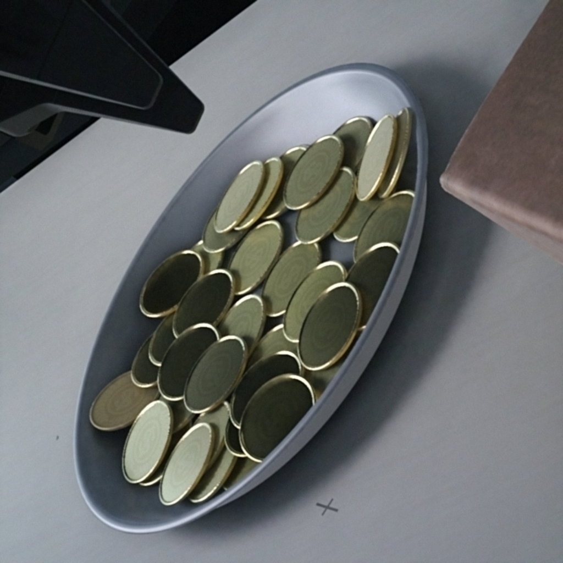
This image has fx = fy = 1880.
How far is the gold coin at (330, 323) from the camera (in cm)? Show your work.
Physical size ≈ 3.3 cm
Edges: (308, 368), (351, 283)
Size in pixels = sqrt((351 - 308)^2 + (368 - 283)^2) = 95 px
Depth = focal length * physical size / size in pixels = 1880 * 3.3 / 95 = 65.3 cm
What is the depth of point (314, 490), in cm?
63.3
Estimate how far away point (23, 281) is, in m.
0.932
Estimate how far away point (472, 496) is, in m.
0.565
